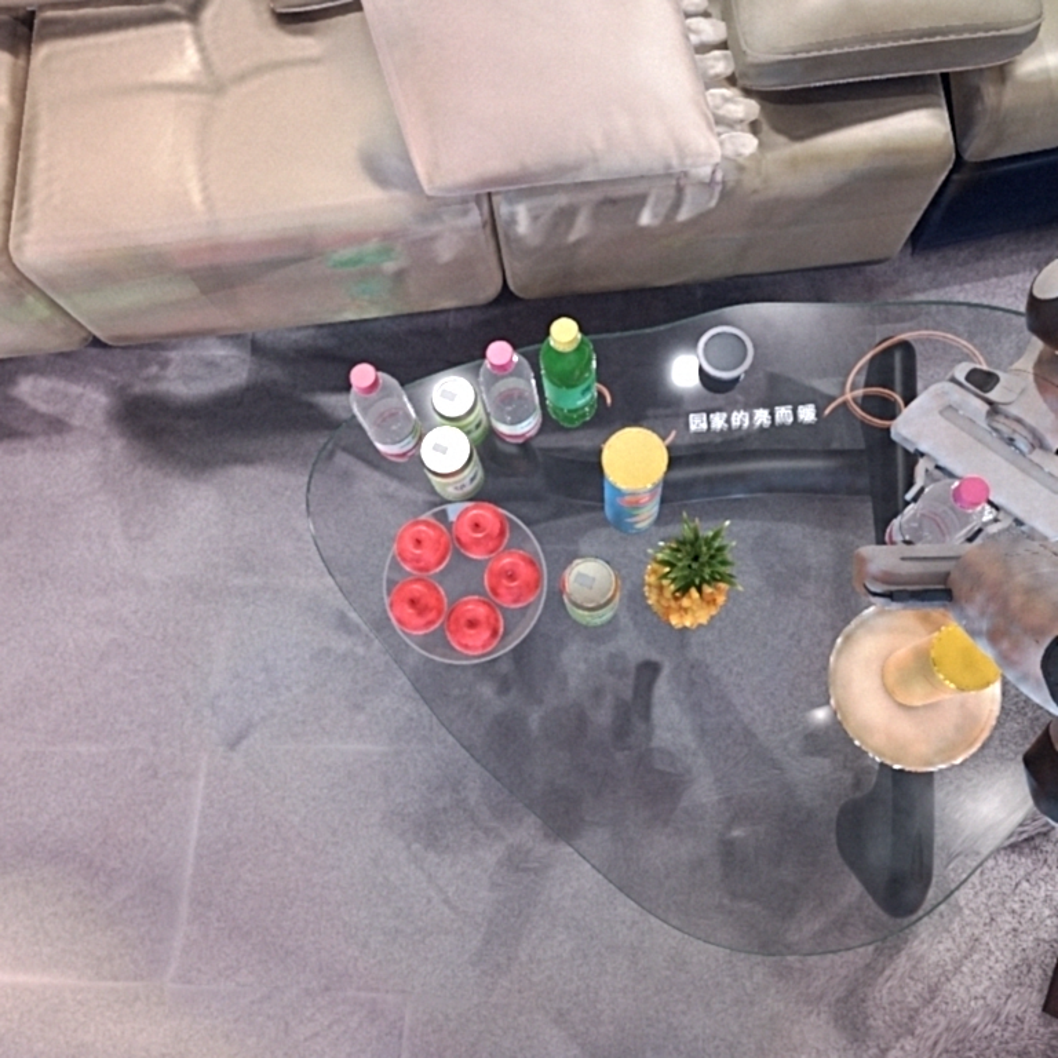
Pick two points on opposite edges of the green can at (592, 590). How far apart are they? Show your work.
Real size ≈ 6.5 cm
Edge pixels: (562, 590), (618, 590)
Size in the image = 618 − 562 = 56 px
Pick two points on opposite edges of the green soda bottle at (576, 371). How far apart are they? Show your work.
Real size ≈ 6.2 cm
Edge pixels: (543, 373), (595, 371)
Size in the image = √((595 − 543)² + (373 − 371)²) = 52 px
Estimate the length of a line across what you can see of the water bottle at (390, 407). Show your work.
Real size ≈ 6.2 cm
Edge pixels: (362, 425), (406, 398)
Size in the image = √((406 − 362)² + (425 − 398)²) = 52 px
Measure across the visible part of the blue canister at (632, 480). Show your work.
Real size ≈ 6.6 cm
Edge pixels: (605, 480), (662, 480)
Size in the image = 662 − 605 = 57 px
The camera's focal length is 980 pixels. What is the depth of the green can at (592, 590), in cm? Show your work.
Depth = focal length × real size ÷ size in the image = 980 × 6.5 ÷ 56 = 113.8 cm
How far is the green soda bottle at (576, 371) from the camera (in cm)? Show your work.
Depth = focal length × real size ÷ size in the image = 980 × 6.2 ÷ 52 = 116.8 cm
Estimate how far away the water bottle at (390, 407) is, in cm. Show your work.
Depth = focal length × real size ÷ size in the image = 980 × 6.2 ÷ 52 = 116.8 cm
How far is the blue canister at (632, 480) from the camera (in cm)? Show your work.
Depth = focal length × real size ÷ size in the image = 980 × 6.6 ÷ 57 = 113.5 cm
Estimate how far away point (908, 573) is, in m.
0.784
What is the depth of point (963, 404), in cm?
101.9
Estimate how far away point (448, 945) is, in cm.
151.0
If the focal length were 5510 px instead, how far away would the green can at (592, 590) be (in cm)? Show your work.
Depth = focal length × real size ÷ size in the image = 5510 × 6.5 ÷ 56 = 639.6 cm
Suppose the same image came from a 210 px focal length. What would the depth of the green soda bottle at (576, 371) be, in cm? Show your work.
Depth = focal length × real size ÷ size in the image = 210 × 6.2 ÷ 52 = 25.0 cm
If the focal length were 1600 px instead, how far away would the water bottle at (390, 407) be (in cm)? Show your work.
Depth = focal length × real size ÷ size in the image = 1600 × 6.2 ÷ 52 = 190.8 cm
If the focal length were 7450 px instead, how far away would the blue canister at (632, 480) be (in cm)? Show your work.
Depth = focal length × real size ÷ size in the image = 7450 × 6.6 ÷ 57 = 862.6 cm
